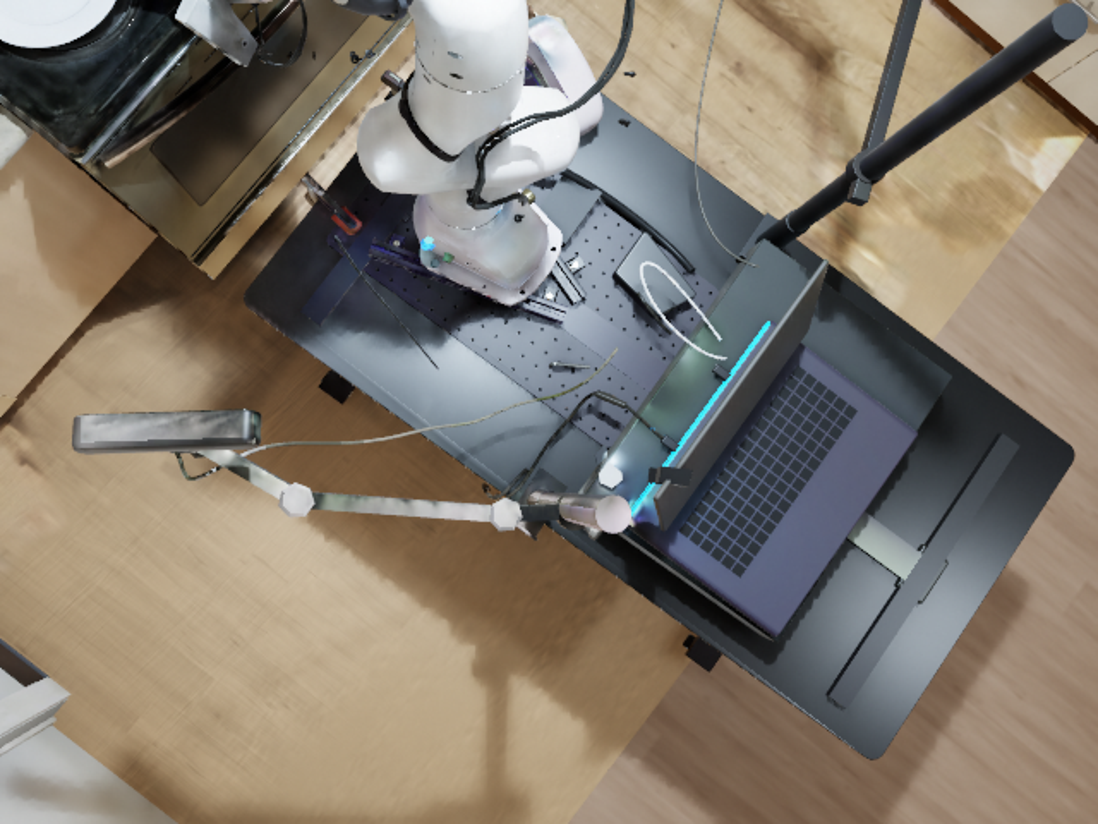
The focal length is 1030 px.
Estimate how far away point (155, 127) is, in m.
1.489
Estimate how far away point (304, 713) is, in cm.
227.0
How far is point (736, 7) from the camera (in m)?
2.480
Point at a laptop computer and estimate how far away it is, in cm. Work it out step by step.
Pixel: (712, 503)
Endpoints: (718, 389), (871, 500)
Apparent size = √((871 - 718)² + (500 - 389)²) = 189 px
Physical size ≈ 27.8 cm
Depth = focal length · physical size / apparent size = 1030 · 27.8 / 189 = 151.5 cm
